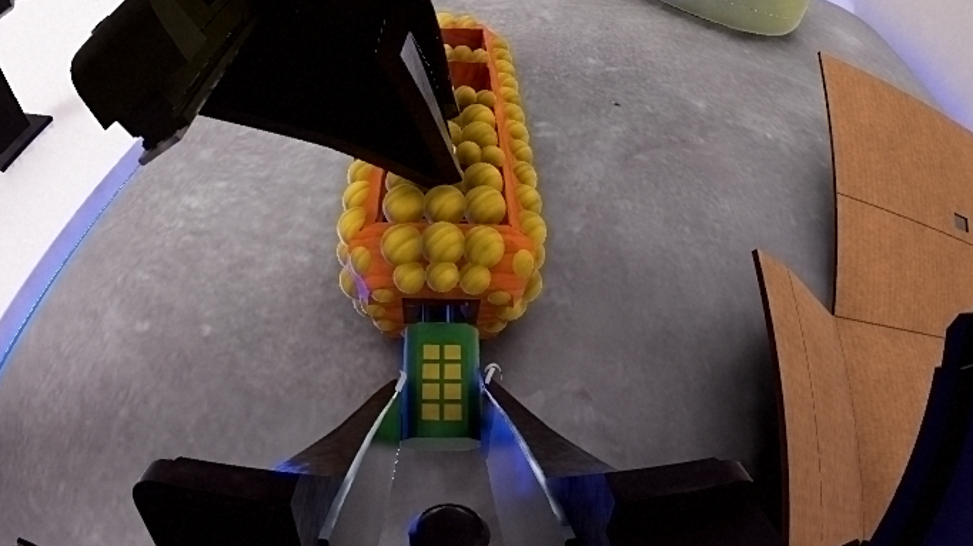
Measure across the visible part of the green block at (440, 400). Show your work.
True span: about 3.7 cm
Edge pixels: (440, 322), (440, 450)
Apparent span = 450 - 322 = 128 px
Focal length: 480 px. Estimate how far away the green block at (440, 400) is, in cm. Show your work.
Distance = focal length * true span / apparent span = 480 * 3.7 / 128 = 13.9 cm
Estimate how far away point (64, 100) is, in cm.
28.9
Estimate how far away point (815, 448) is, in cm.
11.0
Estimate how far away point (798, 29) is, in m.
0.416
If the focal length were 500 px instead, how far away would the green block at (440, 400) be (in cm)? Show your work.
Distance = focal length * true span / apparent span = 500 * 3.7 / 128 = 14.5 cm
